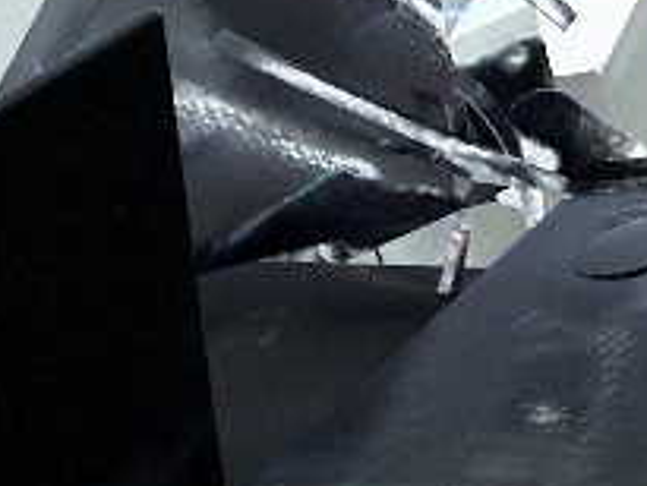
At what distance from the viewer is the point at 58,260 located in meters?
0.527

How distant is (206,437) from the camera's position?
0.614 m

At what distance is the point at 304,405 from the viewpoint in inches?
27.72

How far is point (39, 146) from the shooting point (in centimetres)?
50.9

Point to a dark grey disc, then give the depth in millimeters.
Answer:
[642, 250], 551 millimeters

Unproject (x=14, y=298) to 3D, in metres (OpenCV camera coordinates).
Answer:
(-0.084, 0.015, 0.515)

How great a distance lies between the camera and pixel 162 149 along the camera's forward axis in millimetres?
557

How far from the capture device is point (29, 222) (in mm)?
513

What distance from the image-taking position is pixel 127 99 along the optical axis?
0.537m

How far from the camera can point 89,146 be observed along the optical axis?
528 mm
